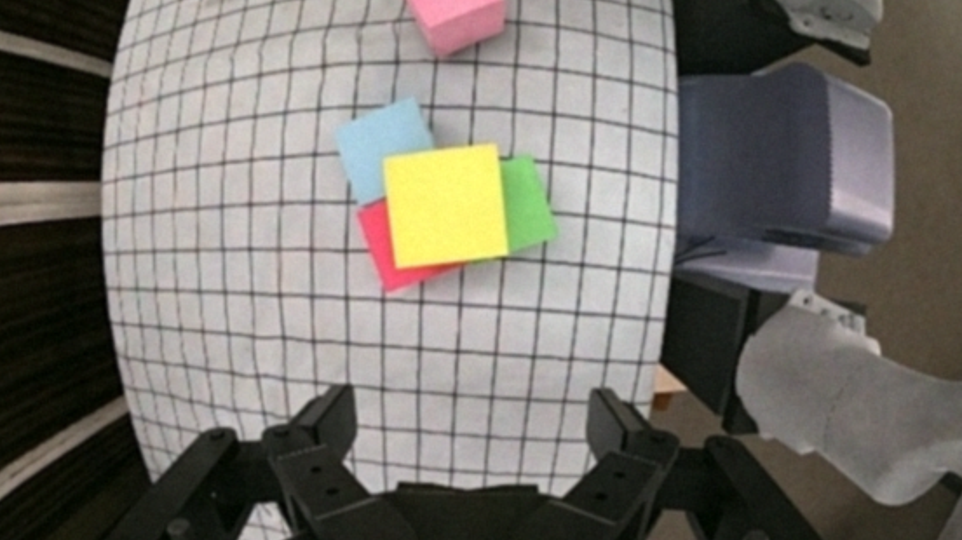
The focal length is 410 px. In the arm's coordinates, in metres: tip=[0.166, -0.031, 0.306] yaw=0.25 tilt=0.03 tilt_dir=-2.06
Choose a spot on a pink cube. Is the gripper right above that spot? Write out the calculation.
Pink cube: pixel (441, 2)
Going straight down, the gripper lands at: (481, 291)
Offset right in the picture ≈ -0.037 m
Offset up in the picture ≈ 0.257 m
Picture right, in the arm's axes = (cos(yaw), sin(yaw)) = (cos(0.25), sin(0.25)) = (0.969, 0.247)
Picture up, in the arm's axes = (-sin(yaw), cos(yaw)) = (-0.247, 0.969)
Move = offset right × picture right + offset up × picture up = -0.037 × (0.969, 0.247) + 0.257 × (-0.247, 0.969) = (-0.099, 0.240) m
New position = tip + move = (0.166, -0.031) + (-0.099, 0.240) = (0.067, 0.209) m
Distance to move = √((-0.099)² + 0.240²) = 0.260 m
Lined up (within 0.02 m)? 0.260 ≥ 0.02, so no
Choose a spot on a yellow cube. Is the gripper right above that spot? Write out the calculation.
Yellow cube: pixel (429, 208)
Going straight down, the gripper lands at: (481, 291)
Offset right in the picture ≈ -0.031 m
Offset up in the picture ≈ 0.075 m
Picture right, in the arm's axes = (cos(yaw), sin(yaw)) = (cos(0.25), sin(0.25)) = (0.969, 0.247)
Picture up, in the arm's axes = (-sin(yaw), cos(yaw)) = (-0.247, 0.969)
Move = offset right × picture right + offset up × picture up = -0.031 × (0.969, 0.247) + 0.075 × (-0.247, 0.969) = (-0.049, 0.065) m
New position = tip + move = (0.166, -0.031) + (-0.049, 0.065) = (0.117, 0.034) m
Distance to move = √((-0.049)² + 0.065²) = 0.081 m
Lined up (within 0.02 m)? 0.081 ≥ 0.02, so no
